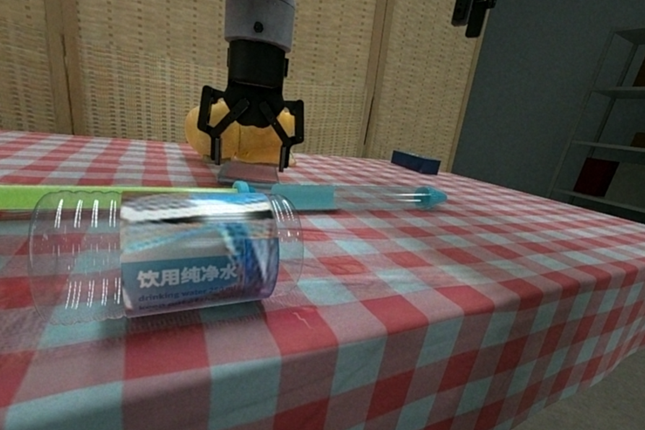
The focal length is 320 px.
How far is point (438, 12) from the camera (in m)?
1.029
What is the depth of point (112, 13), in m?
0.764
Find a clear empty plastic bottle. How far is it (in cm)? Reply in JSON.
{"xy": [91, 243], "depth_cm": 12.0}
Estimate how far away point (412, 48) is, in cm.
102.1
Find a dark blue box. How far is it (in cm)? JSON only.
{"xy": [397, 156], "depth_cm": 93.4}
